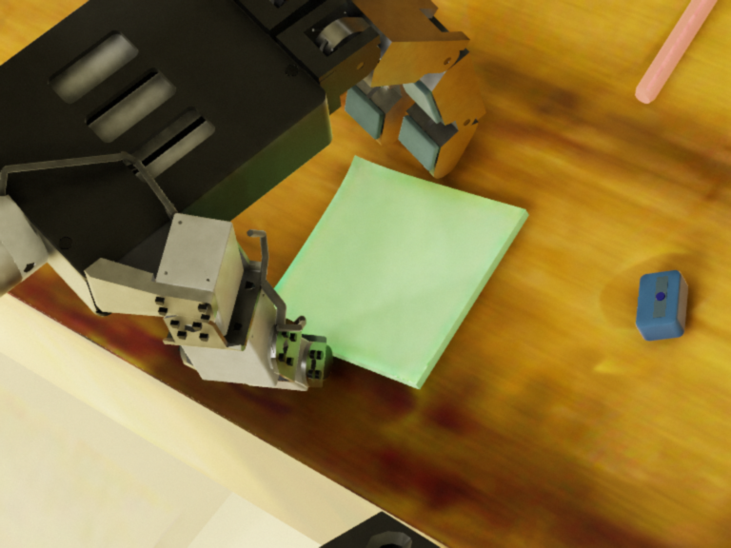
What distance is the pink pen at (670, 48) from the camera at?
116.3 centimetres
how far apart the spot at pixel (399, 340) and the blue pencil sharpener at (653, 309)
11.7 centimetres
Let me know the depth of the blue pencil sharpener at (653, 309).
108.1 centimetres
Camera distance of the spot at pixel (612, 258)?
112.0 centimetres
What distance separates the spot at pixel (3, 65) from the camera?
106.2 centimetres
